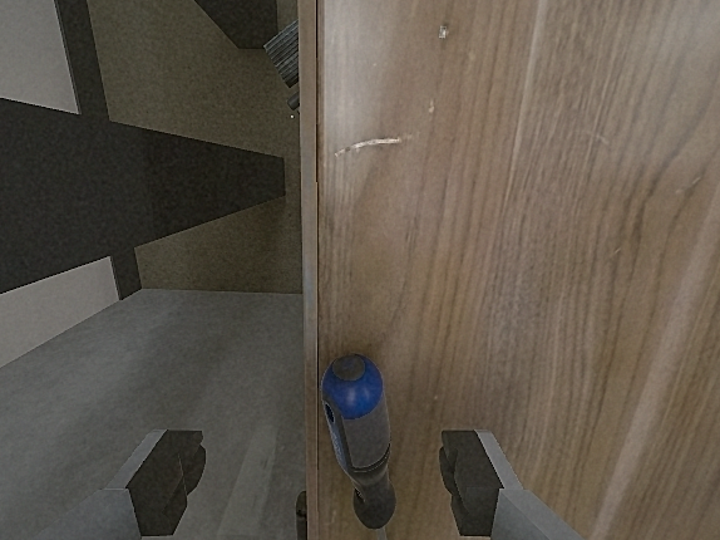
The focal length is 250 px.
Q1. How far ahead of your fingertips is the screwdriver at (351, 376), counting only the way the gripper faces?
(a) 0.07 meters
(b) 0.04 meters
(c) 0.11 meters
A1. b

Q2. Please give the horizontal and the vertical move that line up the jaws with the spot at pixel (518, 146).
(a) right 0.09 meters and up 0.10 meters
(b) left 0.09 meters and down 0.10 meters
(c) left 0.09 meters and up 0.10 meters
(d) right 0.09 meters and down 0.10 meters
A2. a

Q3. The spot at pixel (380, 406) is on the left or the right of the end effector?
(a) left
(b) right
A3. b

Q4. Where's the screwdriver at (351, 376) relative to the claw, left or right?
(a) left
(b) right
A4. b

